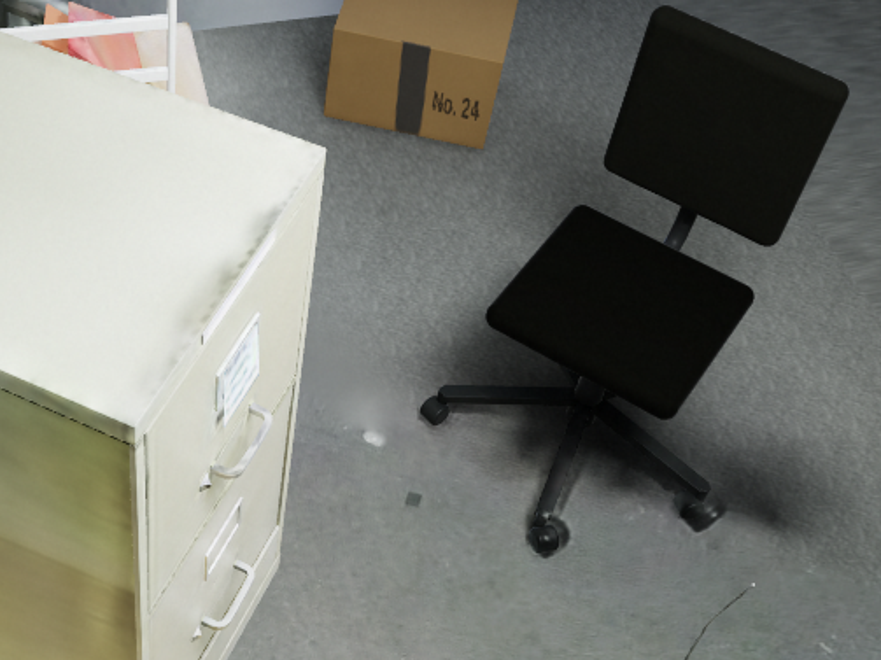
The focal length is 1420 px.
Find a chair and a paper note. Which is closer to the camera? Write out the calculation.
Chair: pixel (612, 301), depth ≈ 291.5 cm
Paper note: pixel (233, 394), depth ≈ 136.6 cm
Depths: 136.6 < 291.5
Closer to the camera: paper note
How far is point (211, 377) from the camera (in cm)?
129.5
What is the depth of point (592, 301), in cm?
291.3
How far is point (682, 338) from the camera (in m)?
2.861
